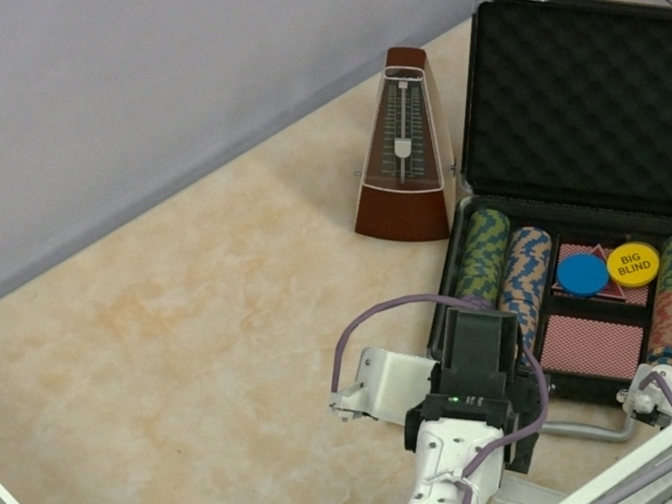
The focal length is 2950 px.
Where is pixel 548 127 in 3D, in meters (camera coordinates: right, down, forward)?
(0.203, -0.119, 2.826)

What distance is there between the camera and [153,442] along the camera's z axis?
2724mm

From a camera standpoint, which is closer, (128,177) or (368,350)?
(368,350)

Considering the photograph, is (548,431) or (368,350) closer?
(368,350)

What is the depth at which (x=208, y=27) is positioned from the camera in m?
2.848

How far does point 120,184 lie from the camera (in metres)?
2.915

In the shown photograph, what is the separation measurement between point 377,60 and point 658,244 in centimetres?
40.3

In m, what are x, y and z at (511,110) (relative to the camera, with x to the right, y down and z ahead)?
(0.168, -0.136, 2.825)

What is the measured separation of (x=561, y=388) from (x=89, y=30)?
549 mm

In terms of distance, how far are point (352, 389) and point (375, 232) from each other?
1.308 ft

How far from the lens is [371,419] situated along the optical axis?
2734 millimetres

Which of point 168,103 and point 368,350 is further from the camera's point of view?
point 168,103

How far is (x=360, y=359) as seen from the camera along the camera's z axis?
250.8cm

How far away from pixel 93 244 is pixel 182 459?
288 mm

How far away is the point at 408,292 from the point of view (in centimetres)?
283.0

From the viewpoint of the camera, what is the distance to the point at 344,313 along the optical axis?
2816 millimetres

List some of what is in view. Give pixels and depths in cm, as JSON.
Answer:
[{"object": "metronome", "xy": [372, 218], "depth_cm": 285.6}, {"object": "blue round disc", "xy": [585, 271], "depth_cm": 280.5}]

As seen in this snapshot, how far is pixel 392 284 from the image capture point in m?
2.837
